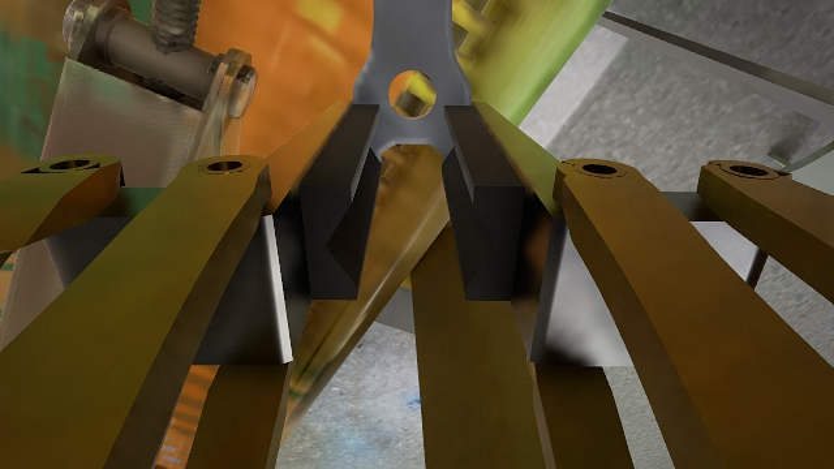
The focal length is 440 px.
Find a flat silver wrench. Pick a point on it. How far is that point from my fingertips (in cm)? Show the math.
Where the fingertips would meet: pixel (411, 141), depth ≈ 12.8 cm
Flat silver wrench: pixel (420, 24), depth ≈ 11.4 cm
Ahead = object depth - fingertip depth = 11.4 - 12.8 = -1.4 cm
Right of the fingertips ≈ 0.2 cm
Down from the fingertips ≈ -2.7 cm
Distance = √(ahead² + right² + down²) = √((-1.4)² + 0.2² + (-2.7)²) = 3.0 cm
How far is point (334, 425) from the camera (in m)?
1.212
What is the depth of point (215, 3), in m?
0.188
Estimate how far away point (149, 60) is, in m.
0.118
